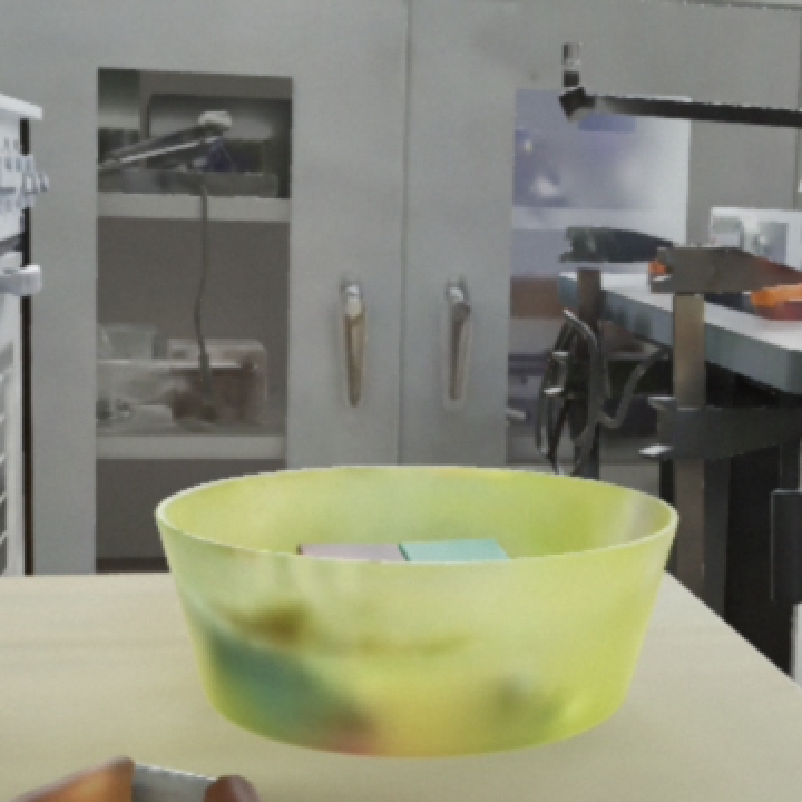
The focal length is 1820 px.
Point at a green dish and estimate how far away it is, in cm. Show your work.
Position in the image: (553, 667)
Edge pixels: (180, 611), (650, 611)
Apparent size = 650 − 180 = 470 px
Actual size ≈ 10.5 cm
Distance from the camera = focal length × actual size / apparent size = 1820 × 10.5 / 470 = 40.7 cm
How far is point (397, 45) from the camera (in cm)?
187.8
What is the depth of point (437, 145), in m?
1.900
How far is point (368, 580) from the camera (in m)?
0.373
